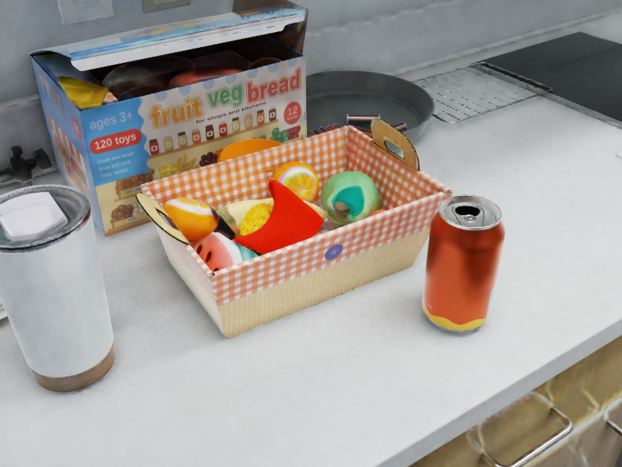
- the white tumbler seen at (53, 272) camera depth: 0.503 meters
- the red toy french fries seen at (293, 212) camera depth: 0.673 meters
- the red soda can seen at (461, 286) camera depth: 0.602 meters
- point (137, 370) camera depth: 0.604 meters
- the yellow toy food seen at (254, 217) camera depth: 0.667 meters
